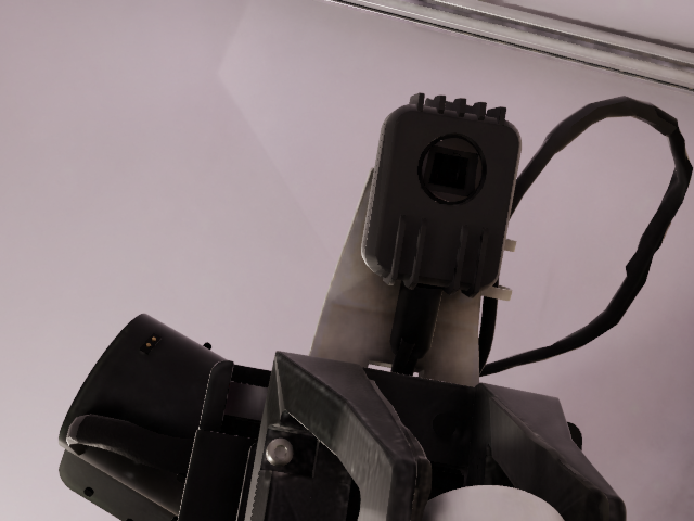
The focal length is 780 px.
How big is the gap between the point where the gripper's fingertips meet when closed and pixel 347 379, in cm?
7.9

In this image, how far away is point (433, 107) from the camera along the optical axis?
0.20 m

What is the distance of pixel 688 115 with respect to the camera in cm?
76.5

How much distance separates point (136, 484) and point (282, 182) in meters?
0.56

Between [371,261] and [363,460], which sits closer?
[363,460]

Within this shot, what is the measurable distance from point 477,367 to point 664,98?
0.64m

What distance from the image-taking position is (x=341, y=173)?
798mm

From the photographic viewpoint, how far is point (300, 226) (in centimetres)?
79.7

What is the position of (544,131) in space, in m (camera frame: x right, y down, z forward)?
(0.198, -0.129, 0.779)

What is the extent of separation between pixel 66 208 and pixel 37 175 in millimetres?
52

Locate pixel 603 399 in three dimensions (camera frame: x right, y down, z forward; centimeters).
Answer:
(24.5, 13.3, 74.5)

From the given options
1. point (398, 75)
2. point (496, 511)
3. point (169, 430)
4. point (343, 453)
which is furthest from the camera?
point (398, 75)

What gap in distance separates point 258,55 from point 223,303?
264 mm

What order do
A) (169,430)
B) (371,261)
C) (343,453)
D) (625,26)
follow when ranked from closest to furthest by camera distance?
(343,453)
(371,261)
(169,430)
(625,26)

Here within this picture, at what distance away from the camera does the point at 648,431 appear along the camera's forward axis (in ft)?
2.42

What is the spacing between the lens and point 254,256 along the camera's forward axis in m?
0.80

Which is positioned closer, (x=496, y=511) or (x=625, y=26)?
(x=496, y=511)

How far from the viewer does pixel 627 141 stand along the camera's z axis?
2.523 feet

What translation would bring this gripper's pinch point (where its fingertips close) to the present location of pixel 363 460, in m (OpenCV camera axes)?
(0.003, -0.020, 0.035)

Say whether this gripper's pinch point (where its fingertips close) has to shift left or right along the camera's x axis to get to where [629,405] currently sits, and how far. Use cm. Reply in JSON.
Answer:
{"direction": "right", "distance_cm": 26.9}

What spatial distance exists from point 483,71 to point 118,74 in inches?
15.33

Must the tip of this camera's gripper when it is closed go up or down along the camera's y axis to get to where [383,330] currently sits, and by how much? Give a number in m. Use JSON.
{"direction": "up", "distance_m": 0.033}

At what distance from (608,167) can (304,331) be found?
1.126 ft

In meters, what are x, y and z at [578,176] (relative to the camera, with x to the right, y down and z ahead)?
(0.229, -0.083, 0.771)

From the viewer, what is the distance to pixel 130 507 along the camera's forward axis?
288 mm

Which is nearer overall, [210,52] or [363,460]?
[363,460]

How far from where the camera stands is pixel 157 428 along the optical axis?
0.26 meters
